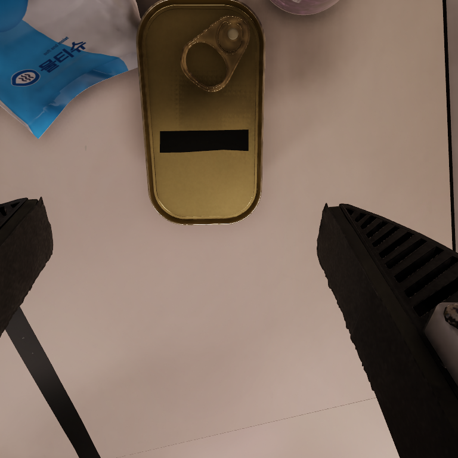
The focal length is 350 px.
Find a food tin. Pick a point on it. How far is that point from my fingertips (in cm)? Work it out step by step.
Where the fingertips would meet: pixel (187, 226), depth ≈ 12.8 cm
Food tin: pixel (215, 145), depth ≈ 16.9 cm
Ahead = object depth − fingertip depth = 16.9 − 12.8 = 4.1 cm
Right of the fingertips ≈ 0.9 cm
Down from the fingertips ≈ -3.9 cm
Distance = √(ahead² + right² + down²) = √(4.1² + 0.9² + (-3.9)²) = 5.7 cm
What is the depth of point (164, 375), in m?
0.27
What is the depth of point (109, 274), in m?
0.24
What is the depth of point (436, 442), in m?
0.06
